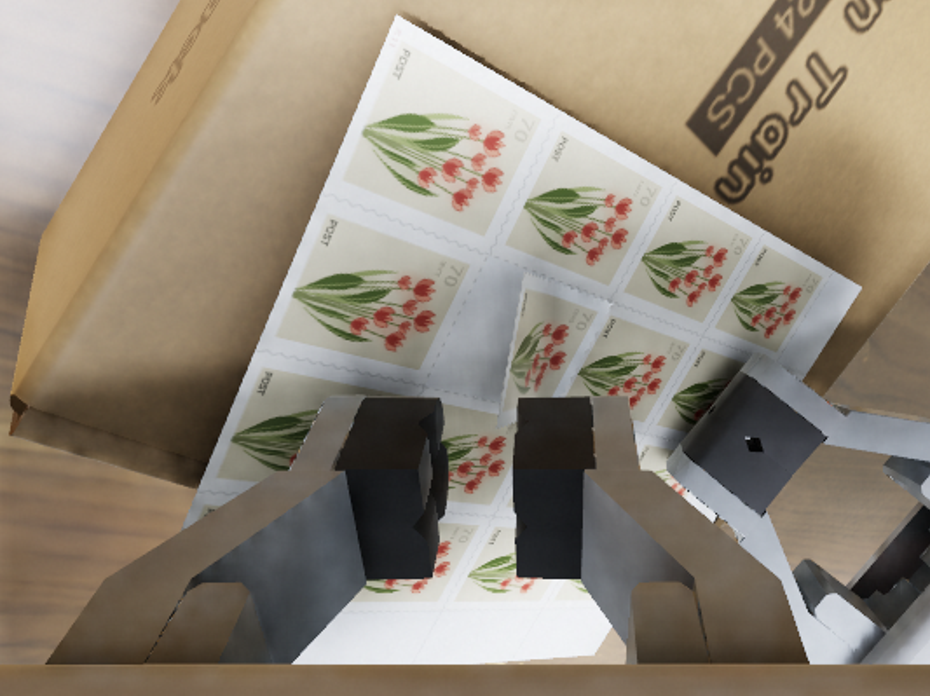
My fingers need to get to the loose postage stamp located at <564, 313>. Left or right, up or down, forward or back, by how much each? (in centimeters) 1.1 centimetres right; 0.9 centimetres up; 1.9 centimetres forward
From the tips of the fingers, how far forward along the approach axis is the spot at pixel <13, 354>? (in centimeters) about 4.7 centimetres
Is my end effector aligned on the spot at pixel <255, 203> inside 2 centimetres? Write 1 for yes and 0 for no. 0
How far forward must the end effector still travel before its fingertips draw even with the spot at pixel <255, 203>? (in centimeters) about 0.7 centimetres
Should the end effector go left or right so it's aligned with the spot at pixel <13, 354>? left
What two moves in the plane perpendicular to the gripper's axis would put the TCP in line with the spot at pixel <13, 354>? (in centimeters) 10.4 centimetres left; 1.6 centimetres down
